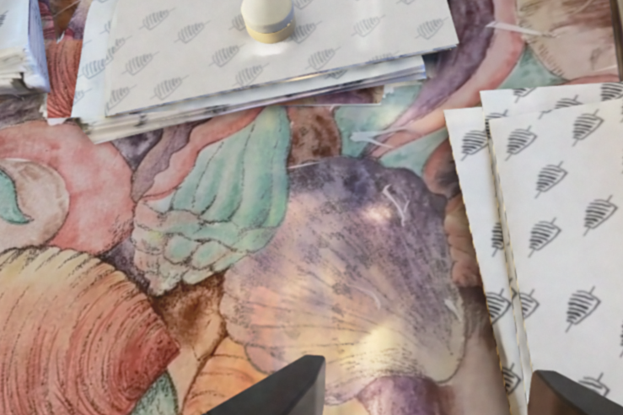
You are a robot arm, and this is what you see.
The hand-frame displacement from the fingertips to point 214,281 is 12.4 cm left, 6.0 cm down and 24.2 cm forward.
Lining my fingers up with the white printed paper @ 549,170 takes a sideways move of 9.6 cm right.
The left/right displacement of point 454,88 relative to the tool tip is 4.1 cm right.
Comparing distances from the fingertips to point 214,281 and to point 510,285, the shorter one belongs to point 510,285.
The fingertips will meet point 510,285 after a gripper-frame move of 6.7 cm right, 5.2 cm down and 22.1 cm forward.
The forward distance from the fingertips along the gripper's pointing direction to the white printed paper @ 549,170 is 26.2 cm.
